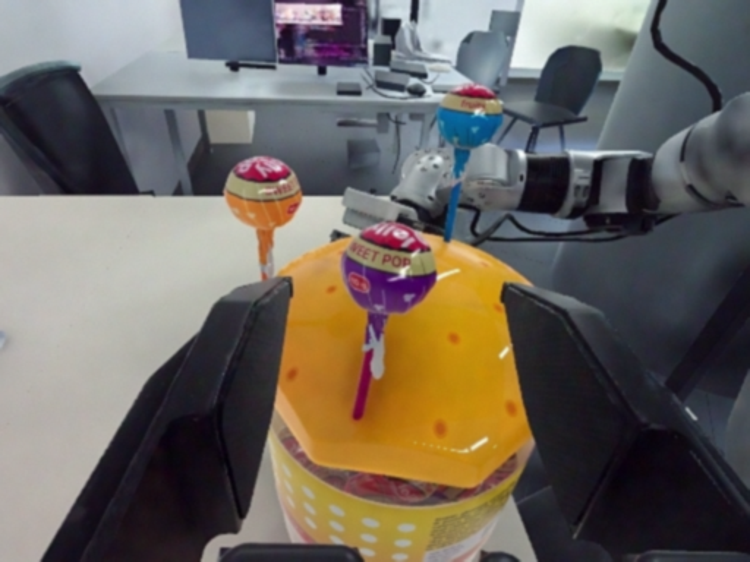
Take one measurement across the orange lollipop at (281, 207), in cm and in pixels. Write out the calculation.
Real size ≈ 2.1 cm
Edge pixels: (246, 224), (301, 199)
Apparent size = √((301 − 246)² + (224 − 199)²) = 60 px
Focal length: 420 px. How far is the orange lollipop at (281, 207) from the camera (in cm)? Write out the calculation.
Distance = focal length × real size ÷ apparent size = 420 × 2.1 ÷ 60 = 14.7 cm
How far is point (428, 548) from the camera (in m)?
0.192
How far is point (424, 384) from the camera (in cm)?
15.2
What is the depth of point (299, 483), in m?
0.190
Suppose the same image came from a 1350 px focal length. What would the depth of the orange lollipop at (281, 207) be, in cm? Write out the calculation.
Distance = focal length × real size ÷ apparent size = 1350 × 2.1 ÷ 60 = 47.2 cm
